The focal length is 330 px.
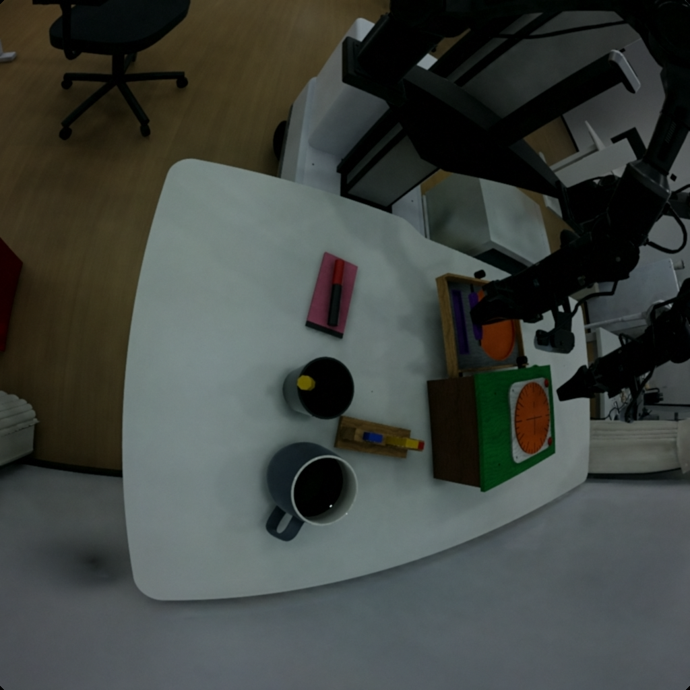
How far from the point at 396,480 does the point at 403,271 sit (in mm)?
337

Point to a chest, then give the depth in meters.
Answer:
(467, 413), 0.453 meters

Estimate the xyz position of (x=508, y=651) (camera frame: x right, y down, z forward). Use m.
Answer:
(0.178, 0.335, 0.222)

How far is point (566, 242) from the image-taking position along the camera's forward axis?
1688mm

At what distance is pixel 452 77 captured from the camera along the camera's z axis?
540 millimetres

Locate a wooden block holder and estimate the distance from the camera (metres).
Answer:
(393, 438), 0.410 metres

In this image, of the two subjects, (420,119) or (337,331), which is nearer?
(337,331)

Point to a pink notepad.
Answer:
[320,293]

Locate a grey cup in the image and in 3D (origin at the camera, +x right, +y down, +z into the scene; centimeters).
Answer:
[321,490], at (-2.7, 17.2, 36.9)

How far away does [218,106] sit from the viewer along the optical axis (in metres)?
1.197

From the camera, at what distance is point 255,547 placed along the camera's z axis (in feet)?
1.181

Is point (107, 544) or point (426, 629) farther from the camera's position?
point (107, 544)

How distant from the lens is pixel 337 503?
14.51 inches

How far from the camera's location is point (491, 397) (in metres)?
0.441

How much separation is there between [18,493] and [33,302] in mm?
638

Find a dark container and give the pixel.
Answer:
(337,379)

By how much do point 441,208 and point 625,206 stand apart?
55.48 inches

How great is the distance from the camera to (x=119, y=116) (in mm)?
963

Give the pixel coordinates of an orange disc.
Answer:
[525,424]

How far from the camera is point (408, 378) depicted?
51.4 centimetres

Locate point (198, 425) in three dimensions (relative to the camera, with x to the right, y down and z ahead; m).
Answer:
(-0.171, 0.094, 0.356)

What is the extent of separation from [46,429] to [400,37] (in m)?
1.300

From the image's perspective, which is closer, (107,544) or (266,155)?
(107,544)
